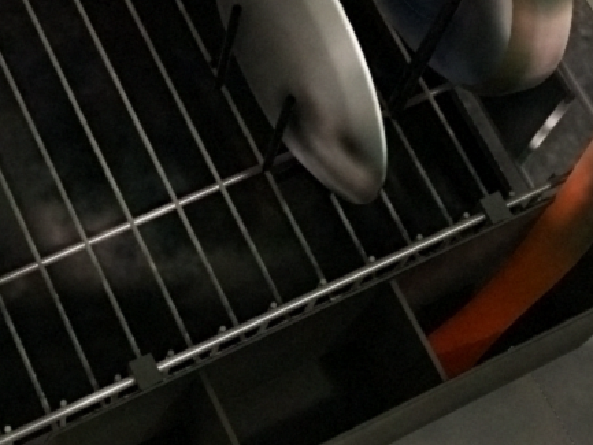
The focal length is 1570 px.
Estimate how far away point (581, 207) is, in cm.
67.9
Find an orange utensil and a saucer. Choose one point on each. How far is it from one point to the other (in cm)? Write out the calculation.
Orange utensil: at (463, 334), depth ≈ 71.7 cm
Saucer: at (304, 32), depth ≈ 66.5 cm
Offset in the image plane ≈ 15.8 cm
Depth offset = 71.7 - 66.5 = 5.2 cm
Distance = sqrt(offset in the image plane^2 + depth offset^2) = sqrt(15.8^2 + 5.2^2) = 16.6 cm
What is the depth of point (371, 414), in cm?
73.7
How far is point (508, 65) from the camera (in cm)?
67.5
